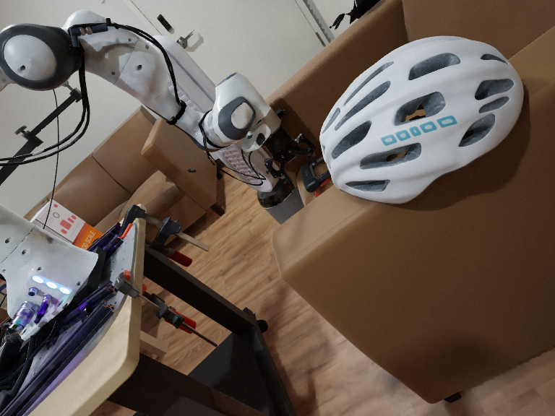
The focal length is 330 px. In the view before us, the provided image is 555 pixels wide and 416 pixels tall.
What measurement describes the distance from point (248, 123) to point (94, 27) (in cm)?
35.3

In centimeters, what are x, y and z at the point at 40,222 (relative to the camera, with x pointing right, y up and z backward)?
(-117.0, -7.0, -163.4)

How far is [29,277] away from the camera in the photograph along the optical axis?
65.9 cm

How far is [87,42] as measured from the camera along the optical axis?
1.977ft

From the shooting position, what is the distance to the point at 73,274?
2.300 feet

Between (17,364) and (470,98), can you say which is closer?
(470,98)

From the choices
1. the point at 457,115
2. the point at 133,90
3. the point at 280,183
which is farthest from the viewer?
the point at 280,183

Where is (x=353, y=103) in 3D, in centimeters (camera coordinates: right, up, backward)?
(9.2, 12.6, -39.8)

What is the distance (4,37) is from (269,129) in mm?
539

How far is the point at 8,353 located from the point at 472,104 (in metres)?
0.976

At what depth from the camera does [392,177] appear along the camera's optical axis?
14.62 inches

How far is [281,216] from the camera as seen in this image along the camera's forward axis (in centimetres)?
150.2

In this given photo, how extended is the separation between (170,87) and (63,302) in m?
0.804

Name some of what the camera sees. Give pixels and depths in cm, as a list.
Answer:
- bike helmet (362, 119): 37.5 cm

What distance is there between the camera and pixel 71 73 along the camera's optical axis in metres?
0.590

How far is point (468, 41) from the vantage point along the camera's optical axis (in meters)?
0.363

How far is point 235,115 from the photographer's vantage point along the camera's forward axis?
78.1 cm

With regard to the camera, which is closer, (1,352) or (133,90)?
(133,90)
